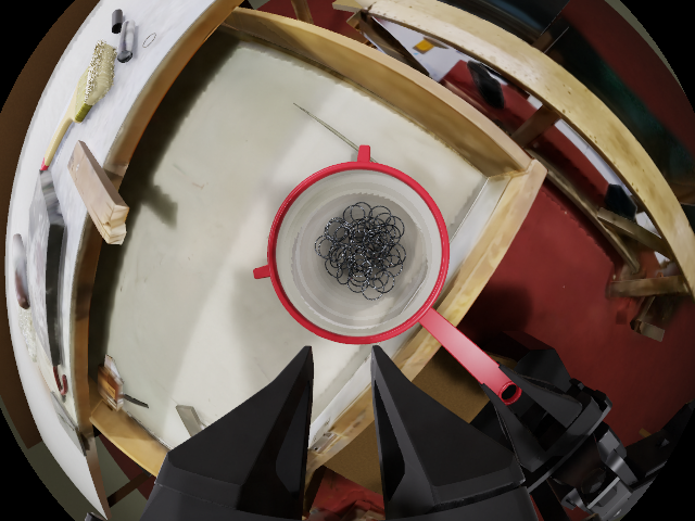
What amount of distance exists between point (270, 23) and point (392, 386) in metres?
0.253

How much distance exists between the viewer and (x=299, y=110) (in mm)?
214

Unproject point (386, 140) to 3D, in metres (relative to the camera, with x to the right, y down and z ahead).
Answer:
(0.035, -0.109, 0.217)

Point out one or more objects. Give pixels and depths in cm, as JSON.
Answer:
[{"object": "red sieve", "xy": [420, 236], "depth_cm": 20.4}, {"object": "dark slab", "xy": [55, 218], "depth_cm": 13.9}, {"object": "reddish-brown box", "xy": [109, 388], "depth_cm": 26.5}, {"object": "wooden block", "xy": [111, 229], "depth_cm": 12.0}, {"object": "rectangular block", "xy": [187, 417], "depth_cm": 26.9}]

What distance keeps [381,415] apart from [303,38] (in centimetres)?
25.0

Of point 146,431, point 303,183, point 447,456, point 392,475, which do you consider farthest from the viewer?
point 146,431

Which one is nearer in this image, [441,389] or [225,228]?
[225,228]

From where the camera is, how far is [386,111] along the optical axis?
8.35 inches

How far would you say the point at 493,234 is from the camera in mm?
168

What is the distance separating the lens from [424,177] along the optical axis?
0.726 ft

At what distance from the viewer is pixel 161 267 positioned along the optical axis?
0.798 feet

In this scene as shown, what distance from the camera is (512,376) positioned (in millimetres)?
150

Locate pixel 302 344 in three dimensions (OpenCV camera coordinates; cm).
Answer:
(-4.6, 8.5, 25.1)

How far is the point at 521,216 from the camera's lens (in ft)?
0.542

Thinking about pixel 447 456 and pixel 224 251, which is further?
pixel 224 251

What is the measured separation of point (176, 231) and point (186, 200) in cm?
3.6

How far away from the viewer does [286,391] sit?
0.214 ft

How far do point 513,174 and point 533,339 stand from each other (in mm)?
690
